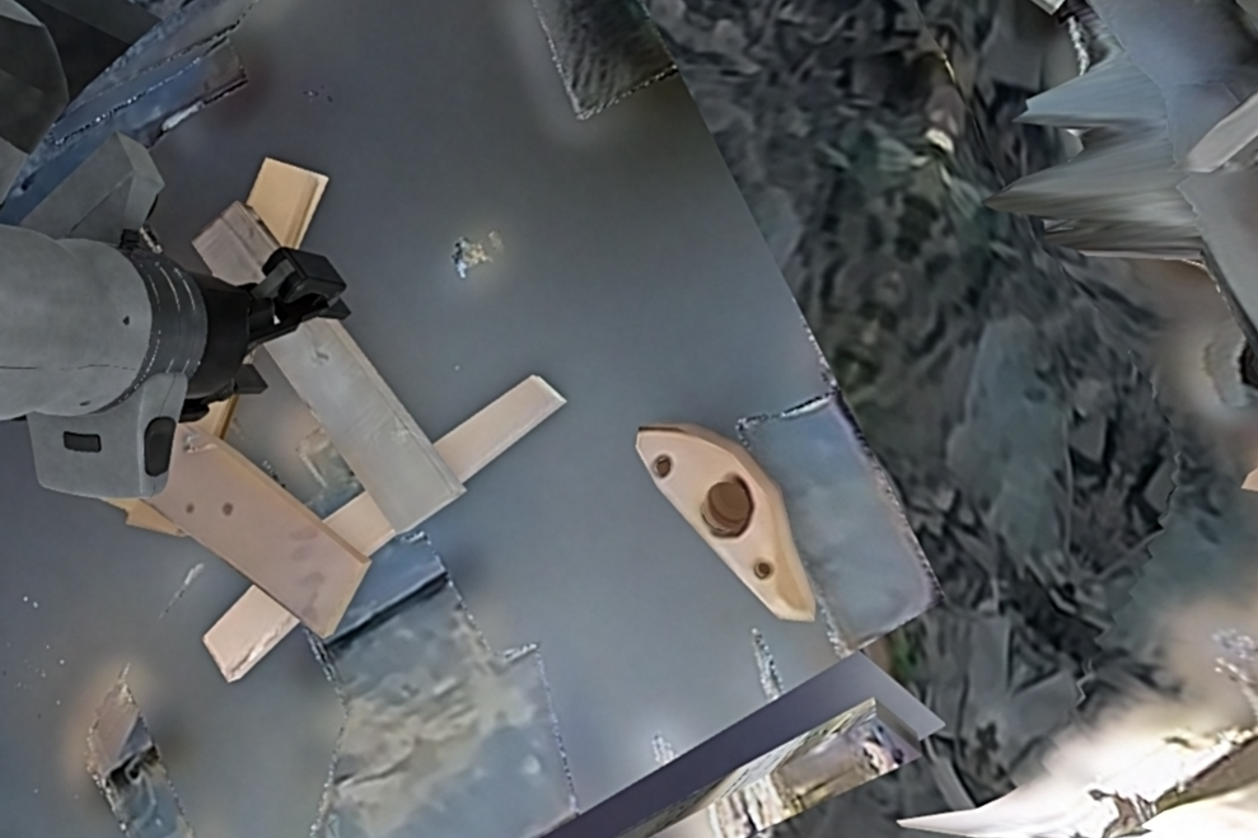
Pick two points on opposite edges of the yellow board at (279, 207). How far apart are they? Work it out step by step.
Actual size ≈ 5.1 cm
Opposite edges: (270, 230), (297, 168)
Size in the image = √((297 − 270)² + (230 − 168)²) = 68 px
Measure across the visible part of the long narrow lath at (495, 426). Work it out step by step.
Actual size ≈ 9.2 cm
Opposite edges: (447, 463), (549, 386)
Size in the image = √((549 − 447)² + (463 − 386)²) = 128 px
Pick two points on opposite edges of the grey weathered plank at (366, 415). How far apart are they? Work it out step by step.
Actual size ≈ 5.3 cm
Opposite edges: (331, 441), (395, 396)
Size in the image = √((395 − 331)² + (441 − 396)²) = 78 px
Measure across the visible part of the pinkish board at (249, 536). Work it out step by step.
Actual size ≈ 6.4 cm
Opposite edges: (228, 564), (284, 490)
Size in the image = √((284 − 228)² + (564 − 490)²) = 93 px
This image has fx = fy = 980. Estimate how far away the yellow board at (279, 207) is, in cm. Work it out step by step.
Depth = focal length × actual size / size in the image = 980 × 5.1 / 68 = 73.5 cm
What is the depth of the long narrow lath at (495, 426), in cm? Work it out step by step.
Depth = focal length × actual size / size in the image = 980 × 9.2 / 128 = 70.4 cm
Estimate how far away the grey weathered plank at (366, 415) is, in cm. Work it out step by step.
Depth = focal length × actual size / size in the image = 980 × 5.3 / 78 = 66.6 cm
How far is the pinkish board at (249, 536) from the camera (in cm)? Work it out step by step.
Depth = focal length × actual size / size in the image = 980 × 6.4 / 93 = 67.4 cm
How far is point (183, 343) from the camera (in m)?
0.507
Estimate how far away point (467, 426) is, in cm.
69.4
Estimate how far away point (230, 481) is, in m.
0.712
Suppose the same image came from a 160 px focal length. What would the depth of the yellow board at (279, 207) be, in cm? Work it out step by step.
Depth = focal length × actual size / size in the image = 160 × 5.1 / 68 = 12.0 cm
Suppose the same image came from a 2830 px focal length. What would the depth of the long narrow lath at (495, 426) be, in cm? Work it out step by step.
Depth = focal length × actual size / size in the image = 2830 × 9.2 / 128 = 203.4 cm
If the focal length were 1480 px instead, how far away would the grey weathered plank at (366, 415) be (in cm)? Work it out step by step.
Depth = focal length × actual size / size in the image = 1480 × 5.3 / 78 = 100.6 cm
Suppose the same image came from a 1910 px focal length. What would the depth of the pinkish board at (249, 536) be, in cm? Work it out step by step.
Depth = focal length × actual size / size in the image = 1910 × 6.4 / 93 = 131.4 cm
